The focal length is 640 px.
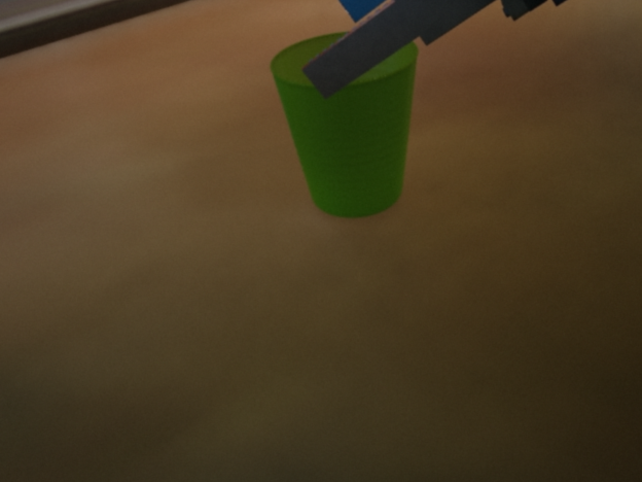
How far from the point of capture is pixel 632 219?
1.052ft

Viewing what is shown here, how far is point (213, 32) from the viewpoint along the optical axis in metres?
0.663

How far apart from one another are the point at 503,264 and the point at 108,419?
18.9 cm

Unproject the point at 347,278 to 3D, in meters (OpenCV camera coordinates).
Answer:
(0.013, 0.018, 0.310)

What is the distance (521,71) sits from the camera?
0.488 m

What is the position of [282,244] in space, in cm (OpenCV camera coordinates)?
(-2.1, 0.2, 33.9)

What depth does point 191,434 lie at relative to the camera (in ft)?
0.801

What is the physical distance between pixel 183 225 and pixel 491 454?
217mm

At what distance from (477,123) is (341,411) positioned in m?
0.252

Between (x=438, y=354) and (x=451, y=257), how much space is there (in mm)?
65

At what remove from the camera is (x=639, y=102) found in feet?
1.389

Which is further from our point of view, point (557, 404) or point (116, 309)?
point (116, 309)

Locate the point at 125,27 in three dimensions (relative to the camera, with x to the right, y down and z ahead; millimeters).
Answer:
(-220, -240, 718)

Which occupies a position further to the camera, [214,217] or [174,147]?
[174,147]

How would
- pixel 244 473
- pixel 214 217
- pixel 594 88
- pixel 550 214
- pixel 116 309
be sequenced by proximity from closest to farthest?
pixel 244 473 → pixel 116 309 → pixel 550 214 → pixel 214 217 → pixel 594 88

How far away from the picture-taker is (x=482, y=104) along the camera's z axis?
449 mm

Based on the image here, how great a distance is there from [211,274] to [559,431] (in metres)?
0.179

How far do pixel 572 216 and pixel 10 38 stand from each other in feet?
2.058

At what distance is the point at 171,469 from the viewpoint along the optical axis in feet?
0.762

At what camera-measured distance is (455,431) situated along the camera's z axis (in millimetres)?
231

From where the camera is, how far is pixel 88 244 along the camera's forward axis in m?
0.361

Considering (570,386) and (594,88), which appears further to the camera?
(594,88)

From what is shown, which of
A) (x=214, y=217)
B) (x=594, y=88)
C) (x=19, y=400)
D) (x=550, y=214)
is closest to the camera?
(x=19, y=400)
